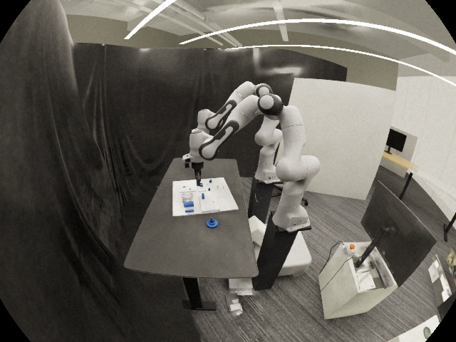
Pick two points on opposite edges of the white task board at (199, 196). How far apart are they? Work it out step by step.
Physical span ≈ 37.8 cm
Endpoints: (173, 199), (231, 194)
Span in the image = √((231 - 173)² + (199 - 194)²) = 58 px
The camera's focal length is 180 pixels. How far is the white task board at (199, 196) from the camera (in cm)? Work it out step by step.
Depth = focal length × physical span / span in the image = 180 × 37.8 / 58 = 117.3 cm
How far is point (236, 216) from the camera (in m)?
0.990
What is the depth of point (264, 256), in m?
1.061
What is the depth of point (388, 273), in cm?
73.4
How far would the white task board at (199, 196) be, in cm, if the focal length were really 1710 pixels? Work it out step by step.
Depth = focal length × physical span / span in the image = 1710 × 37.8 / 58 = 1114.4 cm
